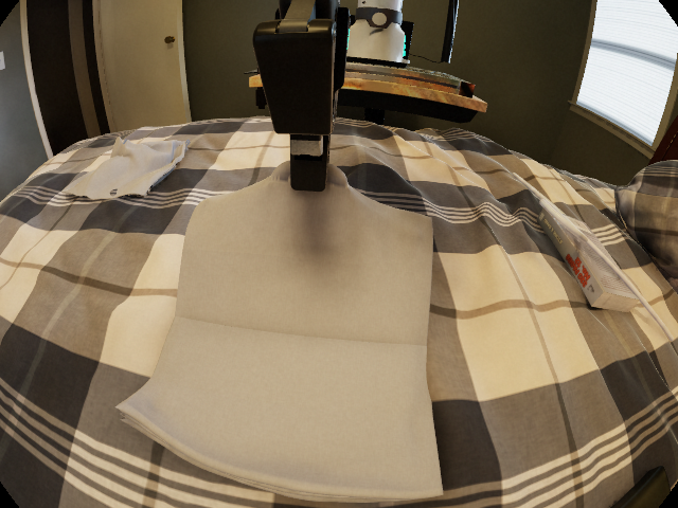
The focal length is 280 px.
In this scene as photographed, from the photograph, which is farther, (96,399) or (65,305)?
(65,305)

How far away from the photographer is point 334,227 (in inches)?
7.03

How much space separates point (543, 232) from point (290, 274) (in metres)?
0.367

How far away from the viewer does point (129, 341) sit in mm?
170

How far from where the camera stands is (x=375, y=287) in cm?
18.2

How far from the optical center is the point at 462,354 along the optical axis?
7.56 inches

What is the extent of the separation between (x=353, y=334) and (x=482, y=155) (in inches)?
19.66

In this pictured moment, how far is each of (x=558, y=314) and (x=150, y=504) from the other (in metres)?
0.358

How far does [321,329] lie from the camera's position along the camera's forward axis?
0.569ft

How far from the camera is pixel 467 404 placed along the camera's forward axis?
152 mm

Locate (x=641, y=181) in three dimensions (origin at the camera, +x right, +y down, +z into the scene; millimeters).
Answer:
(618, -148, 319)

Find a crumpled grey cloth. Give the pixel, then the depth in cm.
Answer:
(125, 164), 33.9 cm

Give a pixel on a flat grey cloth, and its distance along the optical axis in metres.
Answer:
(338, 318), 0.175 metres

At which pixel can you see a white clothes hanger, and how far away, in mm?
[552, 210], 219 mm

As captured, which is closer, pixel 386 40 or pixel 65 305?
pixel 65 305

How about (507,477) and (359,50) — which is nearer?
(507,477)

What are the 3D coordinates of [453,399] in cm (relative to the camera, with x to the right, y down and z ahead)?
(7.3, 9.3, 15.3)

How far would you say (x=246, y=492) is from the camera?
0.115 m

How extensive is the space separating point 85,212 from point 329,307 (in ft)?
1.262

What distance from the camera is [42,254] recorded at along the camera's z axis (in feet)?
0.691
